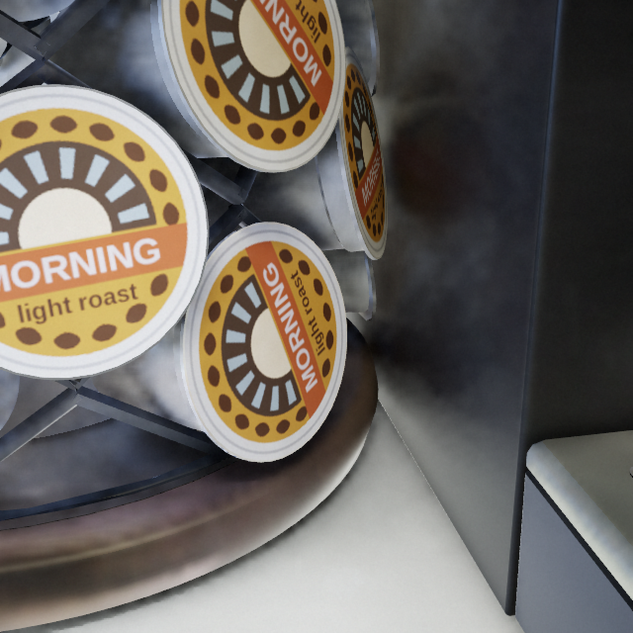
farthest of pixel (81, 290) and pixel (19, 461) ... Pixel (19, 461).
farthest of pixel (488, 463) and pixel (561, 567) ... Pixel (488, 463).
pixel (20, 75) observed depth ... 16 cm.
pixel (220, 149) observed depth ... 17 cm.
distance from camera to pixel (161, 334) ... 17 cm.
